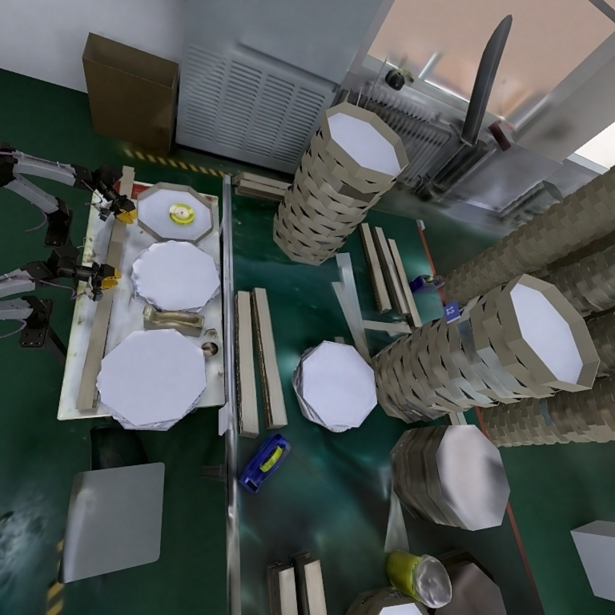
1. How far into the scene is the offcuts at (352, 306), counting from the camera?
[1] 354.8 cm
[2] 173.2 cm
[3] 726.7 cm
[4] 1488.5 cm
2
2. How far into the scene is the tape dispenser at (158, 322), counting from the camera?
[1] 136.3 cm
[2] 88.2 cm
1
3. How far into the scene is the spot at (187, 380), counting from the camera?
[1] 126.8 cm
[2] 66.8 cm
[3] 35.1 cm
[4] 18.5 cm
1
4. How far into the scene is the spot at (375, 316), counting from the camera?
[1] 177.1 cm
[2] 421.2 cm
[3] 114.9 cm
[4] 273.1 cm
1
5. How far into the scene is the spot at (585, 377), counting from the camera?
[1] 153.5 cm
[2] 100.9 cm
2
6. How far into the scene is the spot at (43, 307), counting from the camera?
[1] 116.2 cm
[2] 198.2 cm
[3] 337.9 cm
1
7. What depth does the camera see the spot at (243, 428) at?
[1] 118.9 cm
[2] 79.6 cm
1
